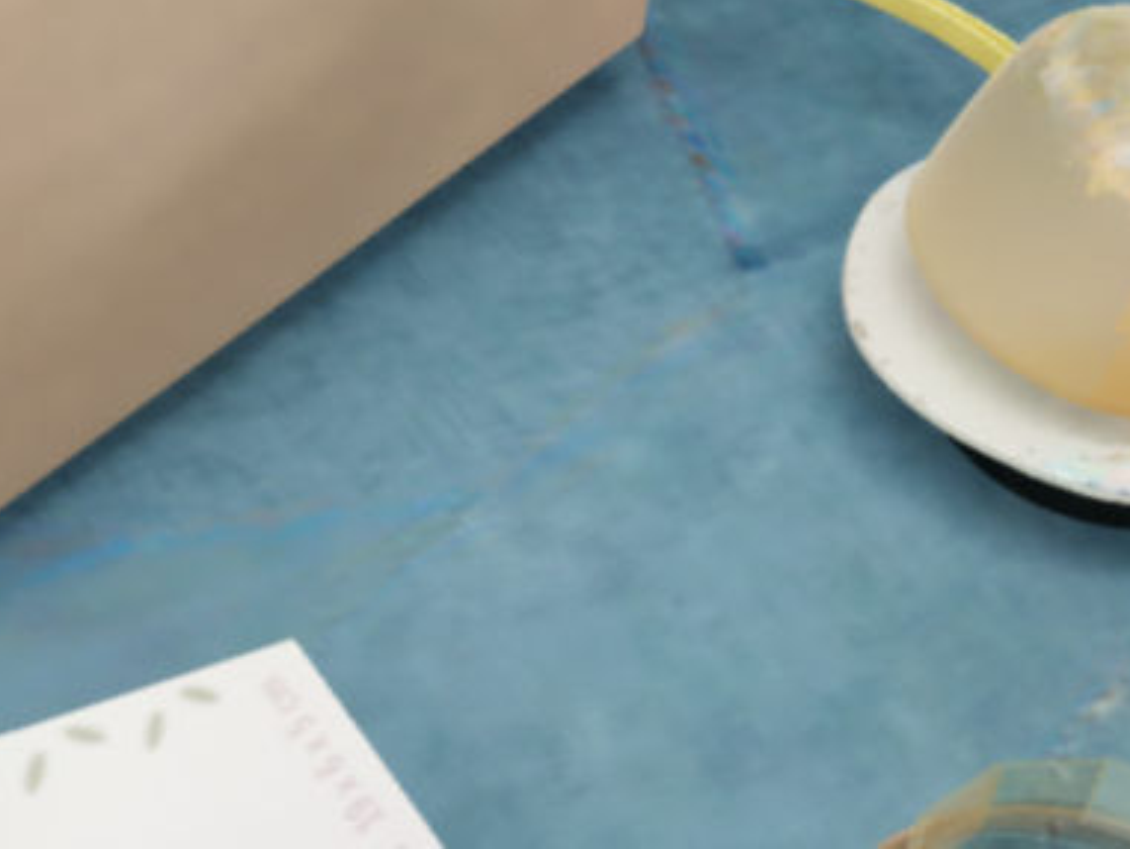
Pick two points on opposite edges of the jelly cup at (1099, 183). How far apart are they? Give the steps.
True span ~ 8.5 cm
Endpoints: (1093, 6), (1111, 501)
Span in pixels = sqrt((1111 - 1093)**2 + (501 - 6)**2) = 495 px
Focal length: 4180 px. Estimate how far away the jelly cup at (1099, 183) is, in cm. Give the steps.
Depth = focal length * true span / span in pixels = 4180 * 8.5 / 495 = 71.8 cm
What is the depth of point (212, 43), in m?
0.648
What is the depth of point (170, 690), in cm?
61.1
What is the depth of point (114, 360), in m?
0.687
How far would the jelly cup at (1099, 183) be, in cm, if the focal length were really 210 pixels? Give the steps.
Depth = focal length * true span / span in pixels = 210 * 8.5 / 495 = 3.6 cm
